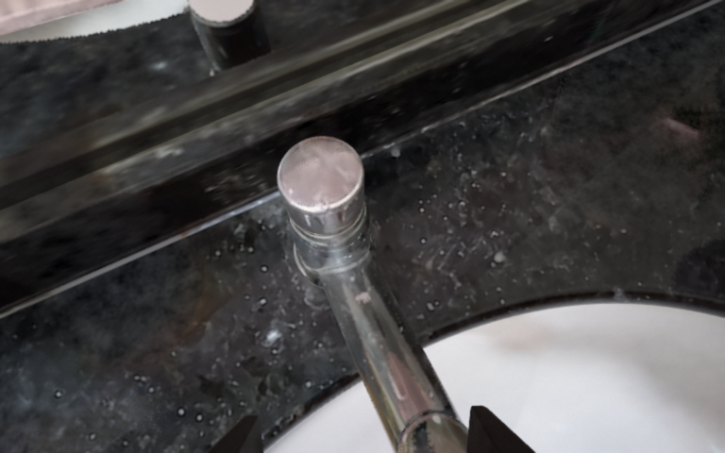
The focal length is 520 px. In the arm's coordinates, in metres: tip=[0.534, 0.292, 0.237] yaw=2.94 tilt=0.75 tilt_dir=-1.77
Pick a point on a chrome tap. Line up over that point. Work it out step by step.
Chrome tap: at (312, 173)
Where the gripper would land: (367, 427)
Offset right in the picture ≈ -0.018 m
Offset up in the picture ≈ 0.085 m
Picture right, in the arm's axes = (cos(yaw), sin(yaw)) = (cos(2.94), sin(2.94)) = (-0.980, 0.200)
Picture up, in the arm's axes = (-sin(yaw), cos(yaw)) = (-0.200, -0.980)
Move = offset right × picture right + offset up × picture up = -0.018 × (-0.980, 0.200) + 0.085 × (-0.200, -0.980) = (0.001, -0.087) m
New position = tip + move = (0.534, 0.292) + (0.001, -0.087) = (0.535, 0.205) m
Distance to move = √(0.001² + (-0.087)²) = 0.087 m
Lined up before moving (within 0.02 m)? 0.087 ≥ 0.02, so no
